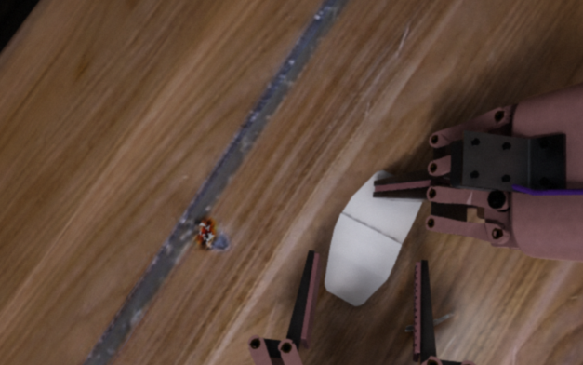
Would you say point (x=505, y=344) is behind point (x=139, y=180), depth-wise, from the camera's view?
nope

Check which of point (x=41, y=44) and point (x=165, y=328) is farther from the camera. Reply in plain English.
Between point (x=41, y=44) and point (x=165, y=328), the one lying at greater depth is point (x=41, y=44).

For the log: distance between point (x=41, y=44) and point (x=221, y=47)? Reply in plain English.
Straight-line distance, point (x=41, y=44) to point (x=221, y=47): 18.2 cm.

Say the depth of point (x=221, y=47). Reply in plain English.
The camera is separated from point (x=221, y=47) by 40.8 cm.

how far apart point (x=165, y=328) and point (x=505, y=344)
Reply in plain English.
The real-world distance between point (x=165, y=328) and point (x=505, y=344) is approximately 25.8 cm.

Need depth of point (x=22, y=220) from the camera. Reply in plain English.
The camera sees point (x=22, y=220) at a depth of 41.9 cm.

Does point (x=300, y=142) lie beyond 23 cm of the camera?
yep

